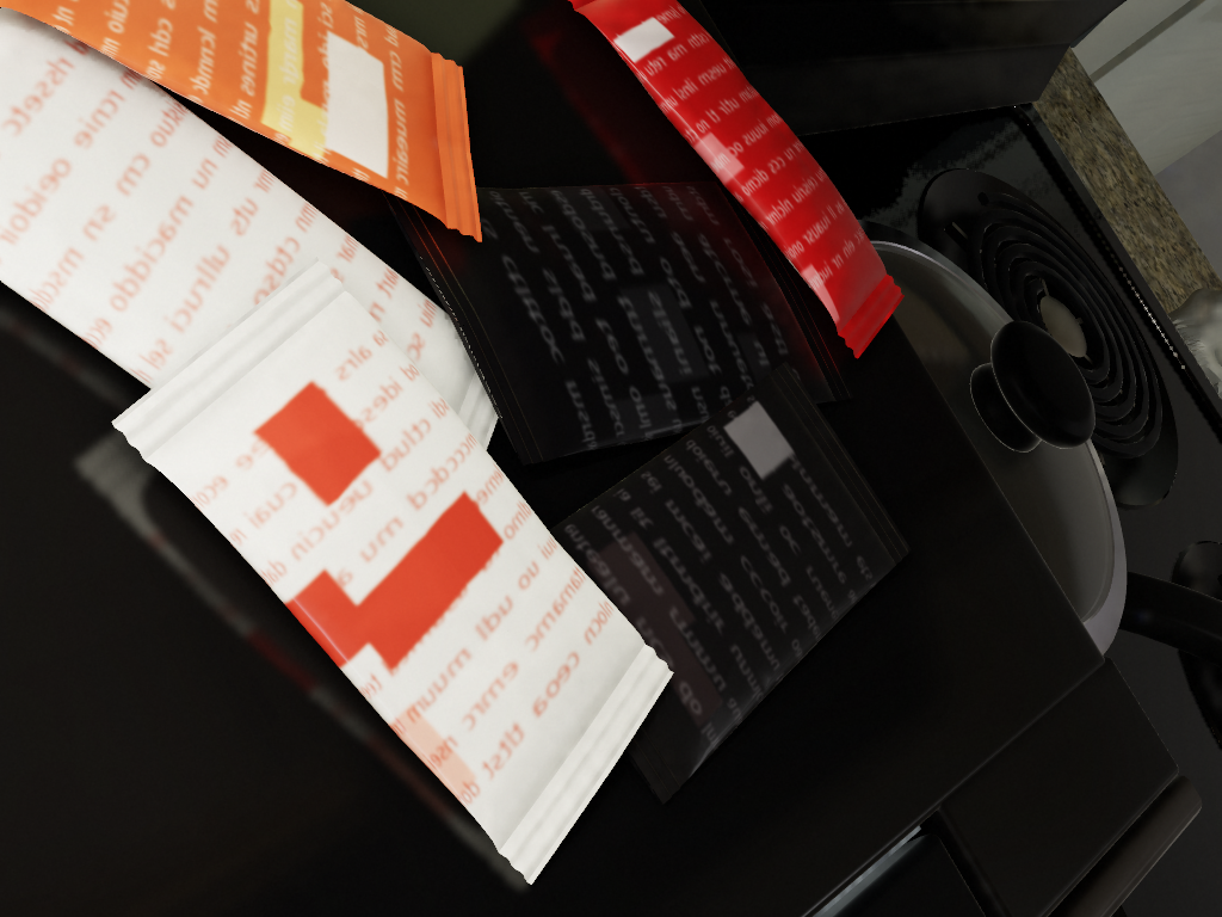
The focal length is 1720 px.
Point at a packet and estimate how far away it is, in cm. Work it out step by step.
Location: (526, 703)
Edges: (214, 339), (606, 775)
Apparent size = sqrt((606 - 214)^2 + (775 - 339)^2) = 586 px
Real size ≈ 9.5 cm
Distance from the camera = focal length * real size / apparent size = 1720 * 9.5 / 586 = 27.9 cm
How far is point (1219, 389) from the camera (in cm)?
126.3
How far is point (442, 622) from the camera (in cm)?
27.0
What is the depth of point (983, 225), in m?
1.05
